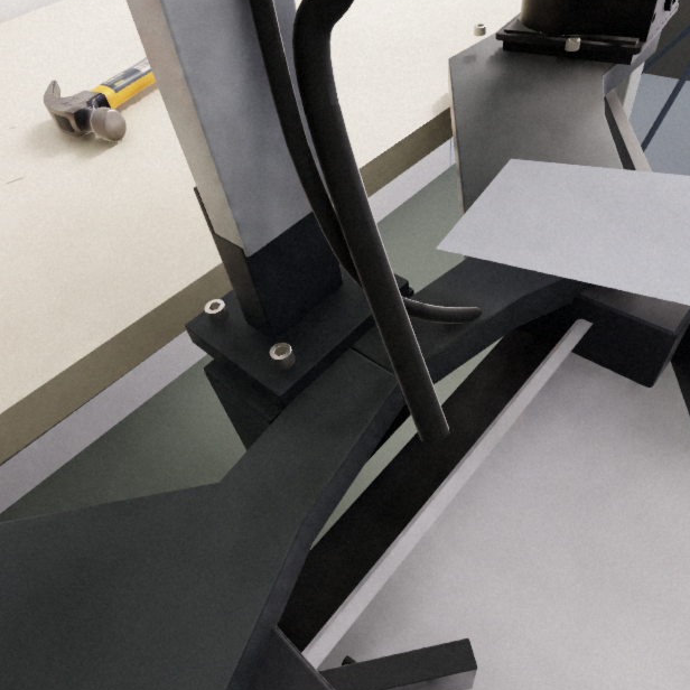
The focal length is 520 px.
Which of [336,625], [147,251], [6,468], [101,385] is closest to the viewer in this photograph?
[336,625]

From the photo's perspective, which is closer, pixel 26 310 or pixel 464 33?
pixel 26 310

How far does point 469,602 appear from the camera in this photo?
185mm

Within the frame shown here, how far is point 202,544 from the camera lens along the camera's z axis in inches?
6.36

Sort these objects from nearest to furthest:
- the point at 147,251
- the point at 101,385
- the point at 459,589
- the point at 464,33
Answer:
the point at 459,589, the point at 101,385, the point at 147,251, the point at 464,33

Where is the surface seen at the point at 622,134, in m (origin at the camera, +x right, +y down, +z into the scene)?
(0.163, -0.124, 0.310)

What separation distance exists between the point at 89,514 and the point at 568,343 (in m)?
0.196

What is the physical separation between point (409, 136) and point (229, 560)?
0.300m

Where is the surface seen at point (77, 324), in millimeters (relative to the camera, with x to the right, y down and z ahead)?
(-140, -11, 274)

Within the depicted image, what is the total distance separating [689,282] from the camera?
18.3 cm

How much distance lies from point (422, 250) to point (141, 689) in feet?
4.509

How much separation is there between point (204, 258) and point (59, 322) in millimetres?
83

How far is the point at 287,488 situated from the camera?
0.558ft

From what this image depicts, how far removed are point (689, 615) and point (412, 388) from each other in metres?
0.118

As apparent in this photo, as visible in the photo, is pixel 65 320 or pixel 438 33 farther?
pixel 438 33

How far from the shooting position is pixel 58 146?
16.69 inches

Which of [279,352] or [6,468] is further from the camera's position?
[6,468]

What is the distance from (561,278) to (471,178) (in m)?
0.085

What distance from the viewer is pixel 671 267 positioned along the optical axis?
189 millimetres

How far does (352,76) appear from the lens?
0.434m

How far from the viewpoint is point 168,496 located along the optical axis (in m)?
0.174

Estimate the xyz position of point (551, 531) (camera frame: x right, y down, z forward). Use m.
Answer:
(0.077, 0.070, 0.197)

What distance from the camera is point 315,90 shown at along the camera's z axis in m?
0.139
